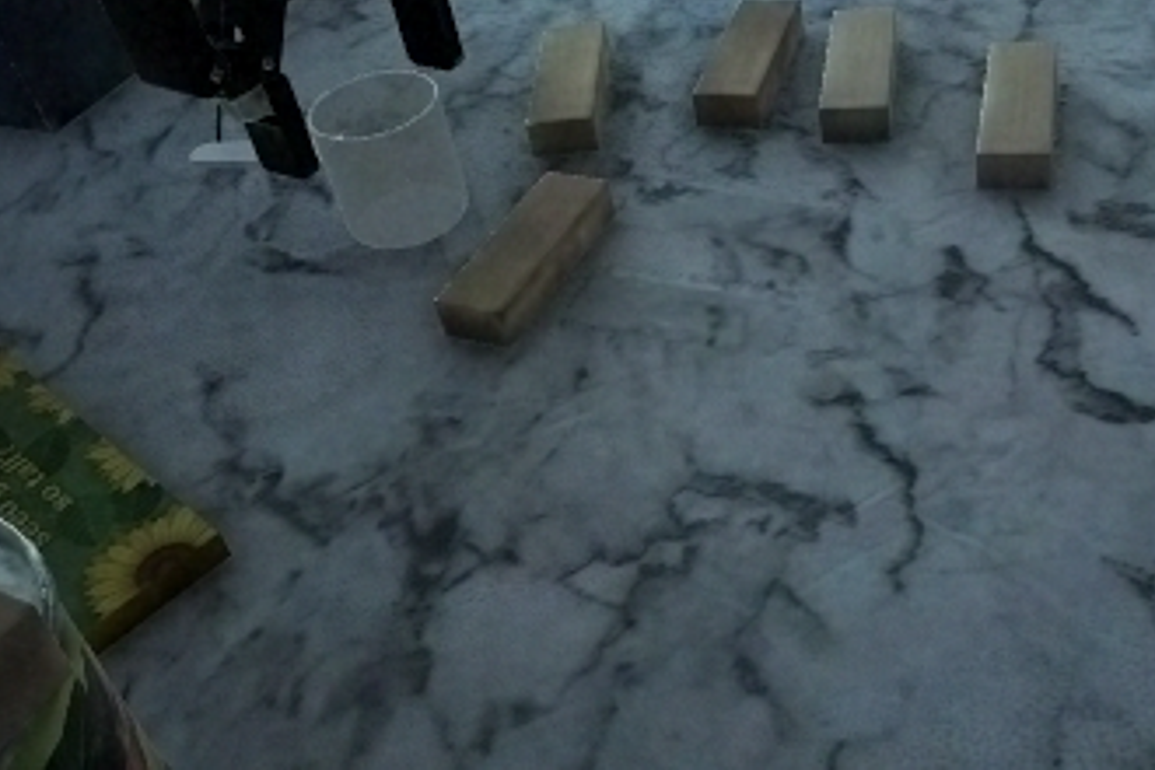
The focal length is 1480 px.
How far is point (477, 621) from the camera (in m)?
0.388
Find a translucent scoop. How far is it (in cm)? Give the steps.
Location: (393, 194)
Endpoints: (361, 77), (410, 244)
Size in the image = sqrt((410 - 361)^2 + (244 - 77)^2) = 174 px
Physical size ≈ 6.4 cm
Depth = focal length * physical size / size in the image = 1480 * 6.4 / 174 = 54.4 cm
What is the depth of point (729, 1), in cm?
64.3
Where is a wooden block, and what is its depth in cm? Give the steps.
Location: (736, 89)
Endpoints: (717, 47), (783, 80)
Size in the image = sqrt((783 - 717)^2 + (80 - 47)^2) = 74 px
Physical size ≈ 2.9 cm
Depth = focal length * physical size / size in the image = 1480 * 2.9 / 74 = 58.0 cm
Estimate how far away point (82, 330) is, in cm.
51.0
